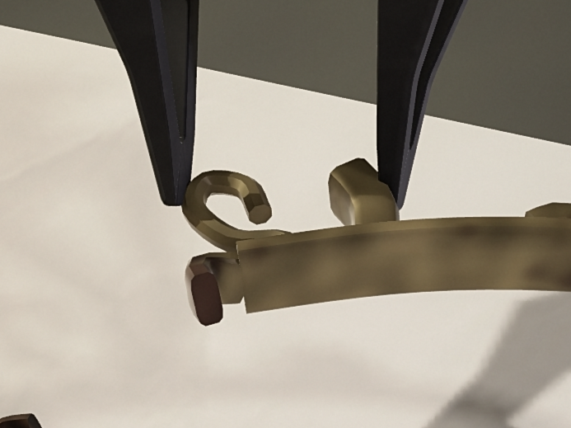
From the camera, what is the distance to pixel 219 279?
1.720ft

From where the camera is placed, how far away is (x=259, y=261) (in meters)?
0.526

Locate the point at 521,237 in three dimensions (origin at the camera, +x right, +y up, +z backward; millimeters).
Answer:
(52, -5, -523)

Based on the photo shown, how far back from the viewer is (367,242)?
20.69 inches

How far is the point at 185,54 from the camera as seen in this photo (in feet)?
1.867

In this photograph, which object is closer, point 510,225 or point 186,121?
point 510,225

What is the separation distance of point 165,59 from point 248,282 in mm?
57

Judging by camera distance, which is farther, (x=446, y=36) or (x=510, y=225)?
(x=446, y=36)

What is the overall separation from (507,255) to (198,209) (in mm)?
76

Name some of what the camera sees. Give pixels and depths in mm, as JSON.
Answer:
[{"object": "brass hook", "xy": [339, 253], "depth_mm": 527}]

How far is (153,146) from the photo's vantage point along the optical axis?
0.548 metres

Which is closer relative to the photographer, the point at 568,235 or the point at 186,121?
the point at 568,235

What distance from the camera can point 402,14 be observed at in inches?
20.76

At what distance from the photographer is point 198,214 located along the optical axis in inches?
21.83

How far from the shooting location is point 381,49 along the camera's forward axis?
20.92 inches

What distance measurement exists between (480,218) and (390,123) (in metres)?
0.031

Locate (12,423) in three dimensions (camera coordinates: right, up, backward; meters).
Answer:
(-0.065, -0.050, -0.573)
